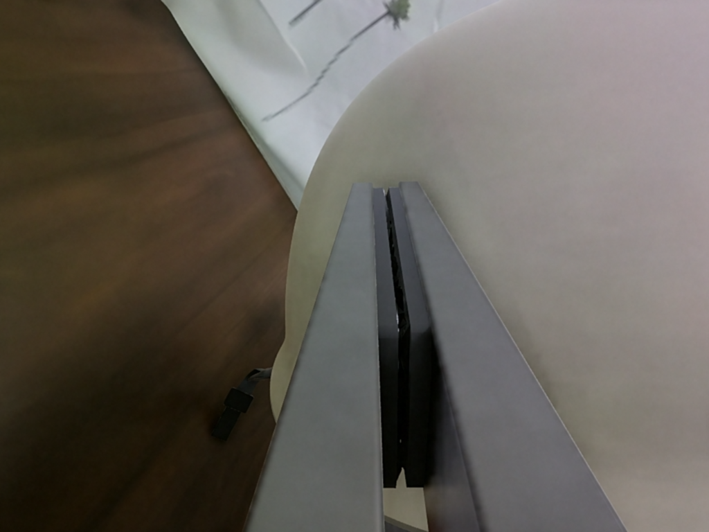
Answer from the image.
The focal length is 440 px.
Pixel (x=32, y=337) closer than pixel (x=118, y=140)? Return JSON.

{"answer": true}

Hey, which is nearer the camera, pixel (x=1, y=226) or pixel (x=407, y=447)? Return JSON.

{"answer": "pixel (x=407, y=447)"}

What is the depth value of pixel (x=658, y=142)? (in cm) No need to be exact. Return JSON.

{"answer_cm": 8}

